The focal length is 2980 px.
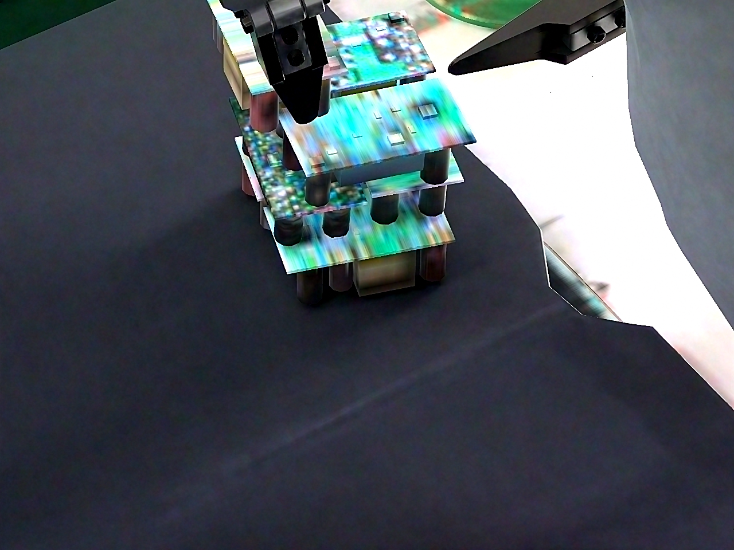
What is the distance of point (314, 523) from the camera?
38.88 inches

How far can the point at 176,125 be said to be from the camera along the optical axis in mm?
1118

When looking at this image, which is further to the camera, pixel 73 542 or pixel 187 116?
pixel 187 116

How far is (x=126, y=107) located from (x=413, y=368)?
0.168 meters

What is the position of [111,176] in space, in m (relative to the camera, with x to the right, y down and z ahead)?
(-0.094, -0.036, 1.098)

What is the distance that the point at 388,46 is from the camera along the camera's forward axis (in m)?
1.043

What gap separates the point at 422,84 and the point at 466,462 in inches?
5.21

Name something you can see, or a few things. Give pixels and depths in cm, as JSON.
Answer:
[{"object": "teal circuit board", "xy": [351, 127], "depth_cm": 101.5}]

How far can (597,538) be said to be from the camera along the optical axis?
3.240ft

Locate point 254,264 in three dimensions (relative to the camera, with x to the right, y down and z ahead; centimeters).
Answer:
(-4.0, -0.4, 106.9)

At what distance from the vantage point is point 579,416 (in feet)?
3.362

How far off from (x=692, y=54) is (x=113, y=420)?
1.849 ft

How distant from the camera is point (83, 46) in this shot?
45.17 inches

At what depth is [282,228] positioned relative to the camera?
1036 millimetres

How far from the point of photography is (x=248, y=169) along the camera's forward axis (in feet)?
3.509

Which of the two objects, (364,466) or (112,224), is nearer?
(364,466)

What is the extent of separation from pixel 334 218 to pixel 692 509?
0.527ft

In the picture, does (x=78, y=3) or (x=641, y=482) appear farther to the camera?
(x=78, y=3)
